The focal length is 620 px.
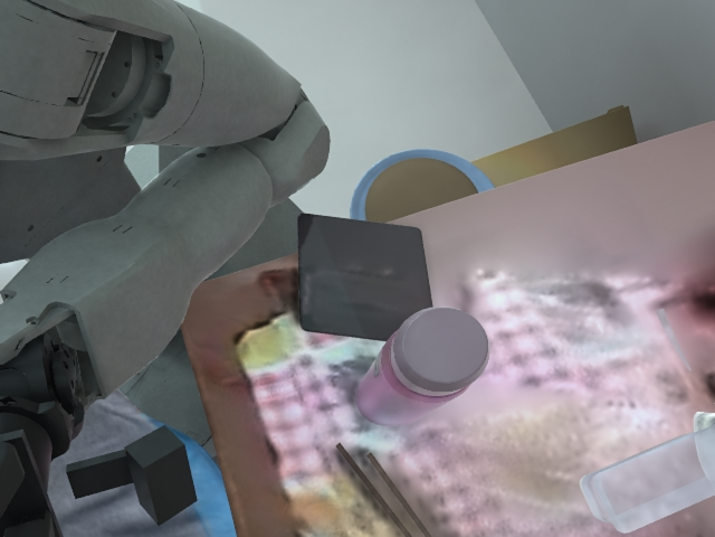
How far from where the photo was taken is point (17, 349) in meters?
0.397

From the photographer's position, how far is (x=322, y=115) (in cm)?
176.3

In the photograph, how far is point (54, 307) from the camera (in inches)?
16.61

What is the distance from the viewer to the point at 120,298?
447 mm

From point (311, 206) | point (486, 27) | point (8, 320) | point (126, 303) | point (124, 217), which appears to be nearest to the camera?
point (8, 320)

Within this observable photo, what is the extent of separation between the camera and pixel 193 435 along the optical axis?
1205 millimetres

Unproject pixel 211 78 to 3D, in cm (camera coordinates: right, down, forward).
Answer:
(-11.1, -14.4, 47.5)

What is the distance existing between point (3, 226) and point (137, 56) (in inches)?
12.41

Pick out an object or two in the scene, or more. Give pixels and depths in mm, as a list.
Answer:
- translucent plastic box [628, 500]: 588 mm
- pink thermos bottle [375, 392]: 559 mm
- chopsticks [368, 482]: 660 mm
- dark grey slab [370, 280]: 738 mm

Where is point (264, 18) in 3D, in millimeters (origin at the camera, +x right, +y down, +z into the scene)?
(-282, -754, 1879)

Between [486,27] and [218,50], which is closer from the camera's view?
[218,50]

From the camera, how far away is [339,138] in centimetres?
173.8

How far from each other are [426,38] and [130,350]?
1633 millimetres

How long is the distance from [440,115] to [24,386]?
153.8 cm

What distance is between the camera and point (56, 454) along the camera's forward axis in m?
0.380

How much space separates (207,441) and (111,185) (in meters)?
0.632

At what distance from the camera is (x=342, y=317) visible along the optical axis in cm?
72.1

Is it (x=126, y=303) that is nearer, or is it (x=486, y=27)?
(x=126, y=303)
